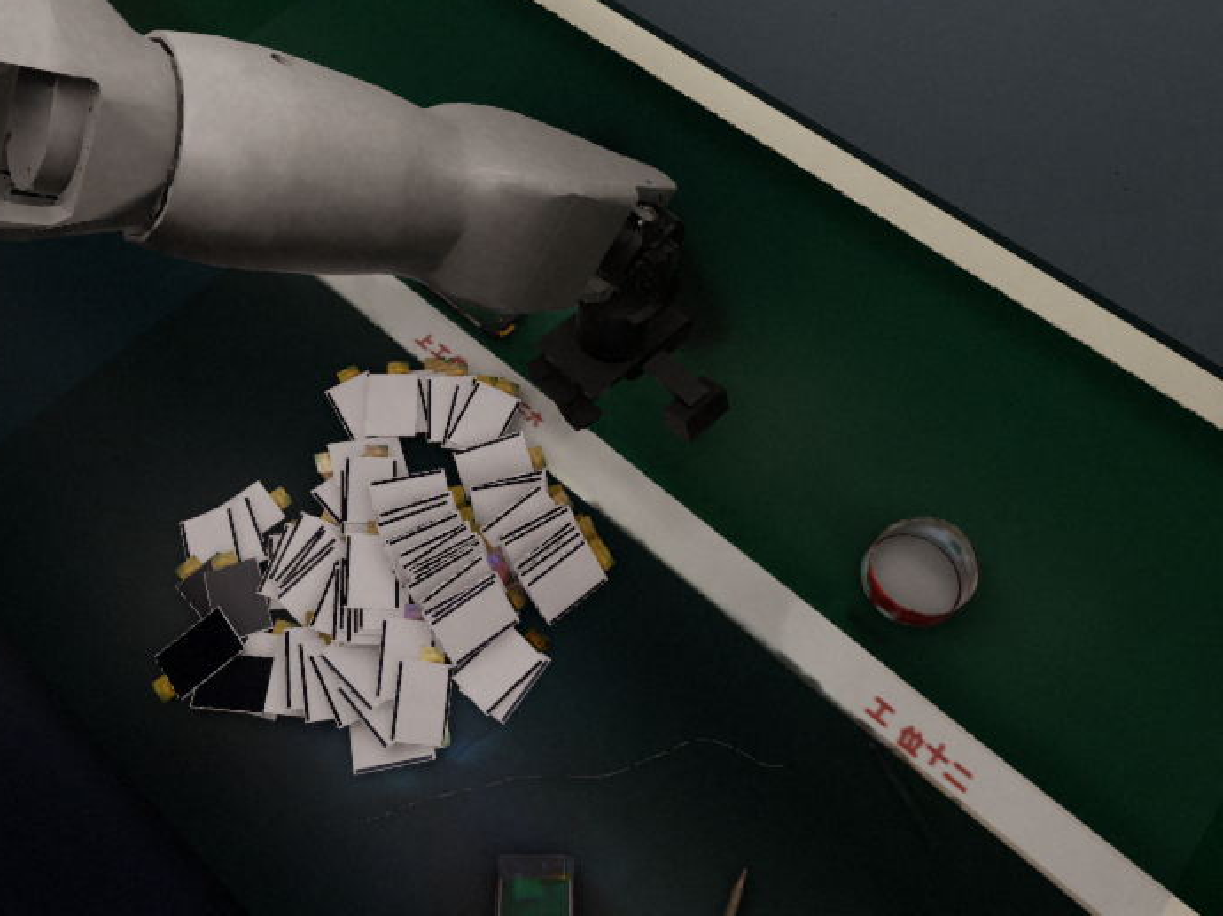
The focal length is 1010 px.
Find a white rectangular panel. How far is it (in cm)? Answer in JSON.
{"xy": [493, 615], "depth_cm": 82.2}
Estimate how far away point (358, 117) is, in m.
0.477
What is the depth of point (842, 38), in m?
0.666
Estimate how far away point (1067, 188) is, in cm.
62.5
